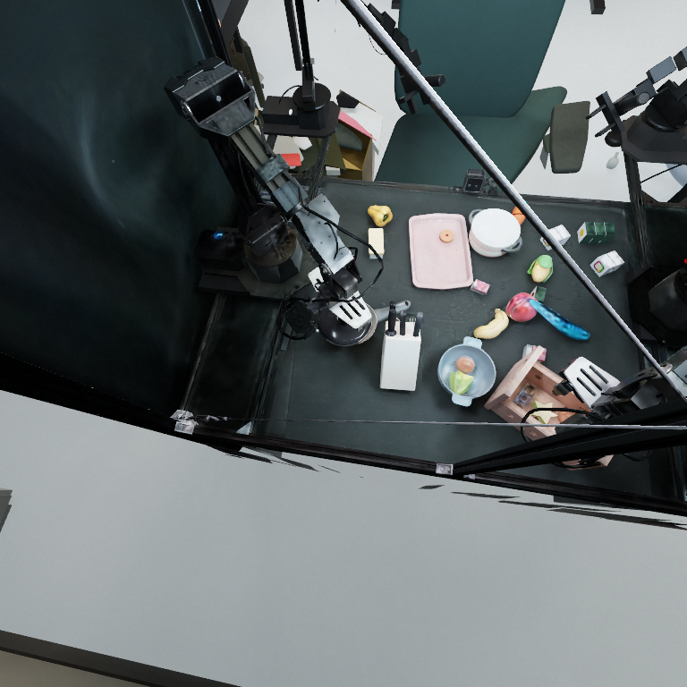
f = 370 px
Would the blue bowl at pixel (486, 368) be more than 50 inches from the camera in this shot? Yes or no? No.
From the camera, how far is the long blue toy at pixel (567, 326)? ~33.1 inches.
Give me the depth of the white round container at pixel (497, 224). ~36.7 inches.
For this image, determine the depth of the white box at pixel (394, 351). ~30.1 inches.
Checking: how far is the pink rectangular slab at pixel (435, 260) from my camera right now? ~37.8 inches.
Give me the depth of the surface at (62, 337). ~20.3 inches.
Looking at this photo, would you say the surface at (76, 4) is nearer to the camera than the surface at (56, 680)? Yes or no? Yes.
